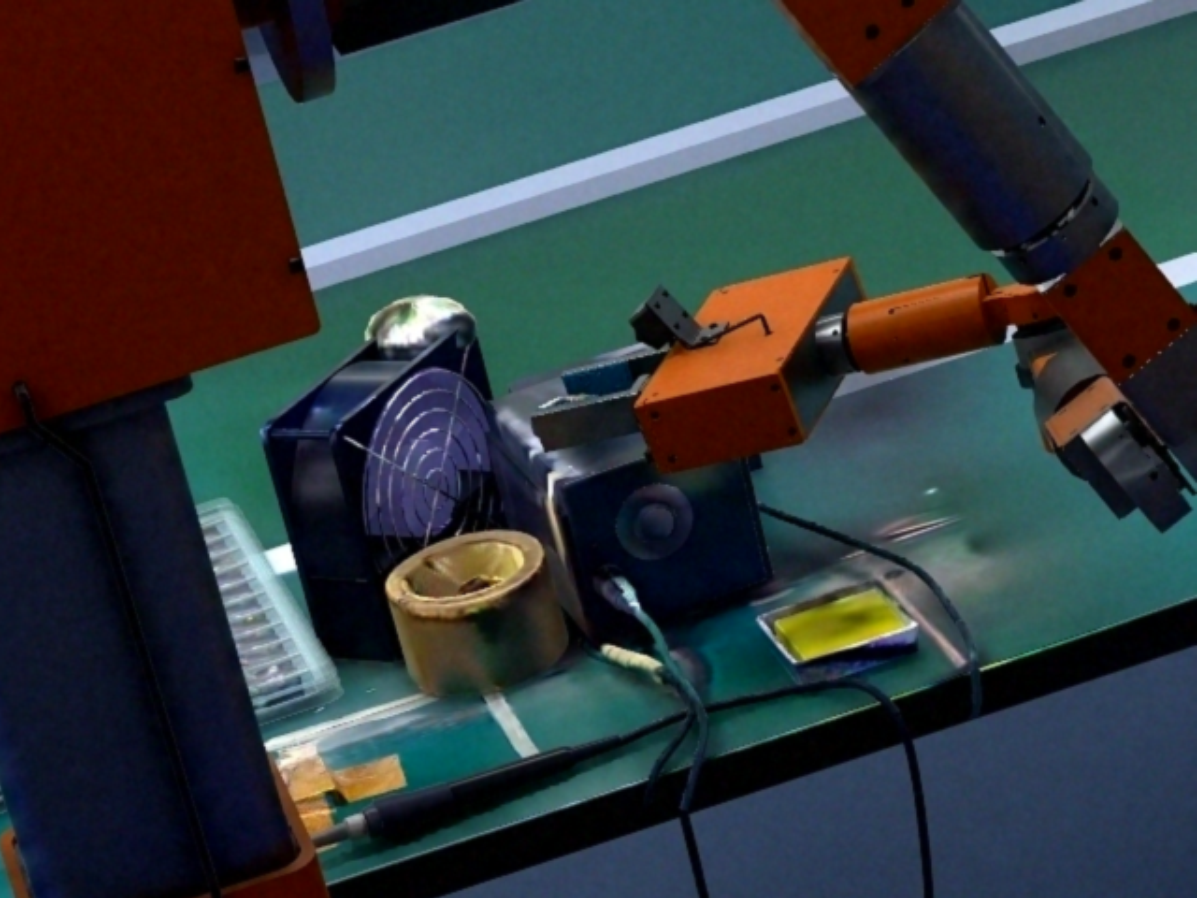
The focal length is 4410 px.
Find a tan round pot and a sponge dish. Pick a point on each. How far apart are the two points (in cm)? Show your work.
Tan round pot: at (483, 642), depth: about 249.1 cm
Sponge dish: at (870, 655), depth: about 241.9 cm
Difference across the image: about 21.2 cm
Depth difference = 249.1 - 241.9 = 7.2 cm
Total distance = sqrt(difference across the image^2 + depth difference^2) = sqrt(21.2^2 + 7.2^2) = 22.4 cm
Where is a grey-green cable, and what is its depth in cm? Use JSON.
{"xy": [634, 610], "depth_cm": 246.9}
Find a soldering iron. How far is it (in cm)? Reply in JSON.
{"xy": [515, 773], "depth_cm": 238.2}
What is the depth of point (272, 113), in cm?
354.3
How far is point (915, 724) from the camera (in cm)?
239.9
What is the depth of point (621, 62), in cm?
345.2
